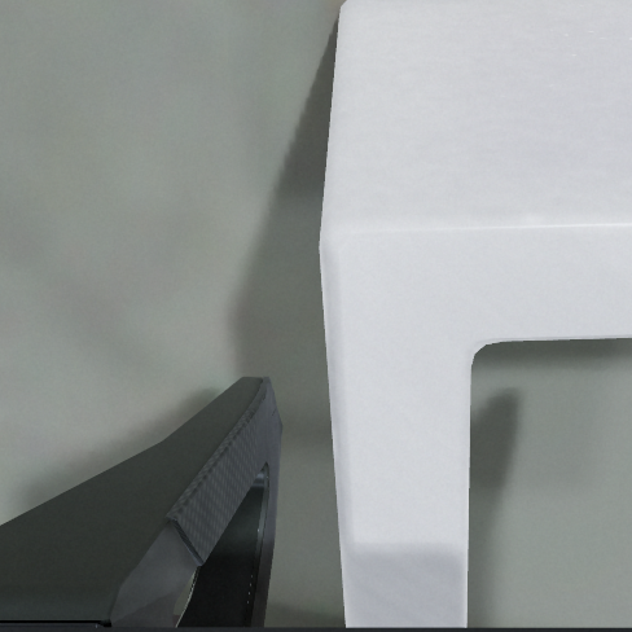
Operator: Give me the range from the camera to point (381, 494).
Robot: 15.1 centimetres
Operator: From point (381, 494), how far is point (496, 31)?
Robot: 7.9 centimetres
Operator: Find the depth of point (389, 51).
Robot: 17.7 centimetres
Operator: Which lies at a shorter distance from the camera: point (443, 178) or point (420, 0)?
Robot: point (443, 178)
